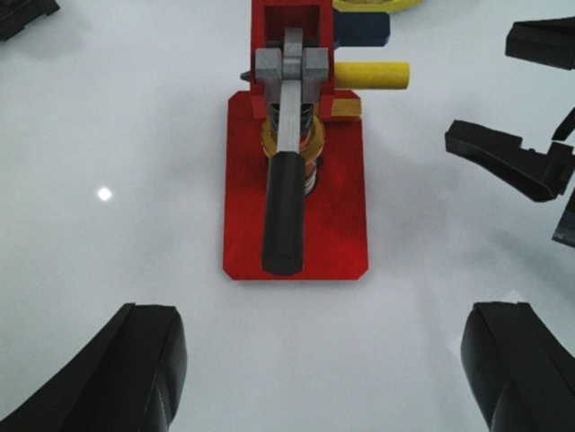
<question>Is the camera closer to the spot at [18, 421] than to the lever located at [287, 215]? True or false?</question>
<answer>true</answer>
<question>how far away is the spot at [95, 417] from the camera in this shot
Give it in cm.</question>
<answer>8.3</answer>
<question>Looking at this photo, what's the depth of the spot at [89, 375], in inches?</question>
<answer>3.3</answer>
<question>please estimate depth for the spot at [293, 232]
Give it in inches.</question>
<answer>7.0</answer>
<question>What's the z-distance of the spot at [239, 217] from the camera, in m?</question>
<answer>0.398</answer>
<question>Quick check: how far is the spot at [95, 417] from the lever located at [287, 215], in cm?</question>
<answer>11.1</answer>
